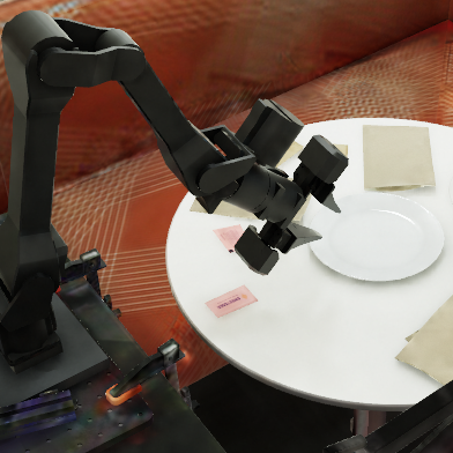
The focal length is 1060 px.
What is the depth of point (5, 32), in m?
1.028
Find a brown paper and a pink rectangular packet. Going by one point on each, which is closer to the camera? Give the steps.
Brown paper: at (396, 154), depth ≈ 163.8 cm
Pink rectangular packet: at (216, 304), depth ≈ 139.8 cm
Depths: 139.8 < 163.8
Closer to the camera: pink rectangular packet
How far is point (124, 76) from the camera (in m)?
1.070
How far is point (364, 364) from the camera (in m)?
1.321
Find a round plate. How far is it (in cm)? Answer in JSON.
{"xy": [370, 235], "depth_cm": 149.7}
